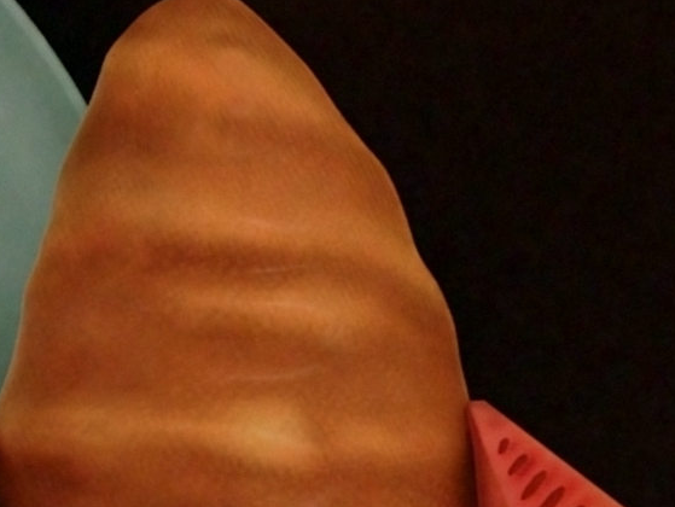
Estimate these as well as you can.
> What depth does the camera see the croissant seen at (281,384) at? Tell me briefly.
It's roughly 6.9 inches from the lens.
> What depth does the camera see point (502,433) at? Tell me briefly.
It's roughly 7.3 inches from the lens.
> What depth does the camera see point (227,144) at? Tell me briefly.
It's roughly 7.2 inches from the lens.
> What depth does the camera see point (511,173) at? Tell me briefly.
It's roughly 10.9 inches from the lens.
